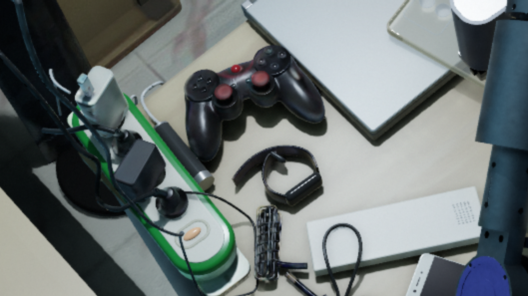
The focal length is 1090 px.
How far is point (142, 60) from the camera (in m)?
2.196
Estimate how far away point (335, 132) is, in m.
1.224
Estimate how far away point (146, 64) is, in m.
2.191
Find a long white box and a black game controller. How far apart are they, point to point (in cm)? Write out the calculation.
Long white box: pixel (427, 213), depth ~ 115.5 cm
Black game controller: pixel (209, 100), depth ~ 121.2 cm
Difference across the image ~ 27.1 cm
Depth difference = 121.2 - 115.5 = 5.7 cm
Straight-line distance = sqrt(difference across the image**2 + depth difference**2) = sqrt(27.1**2 + 5.7**2) = 27.7 cm
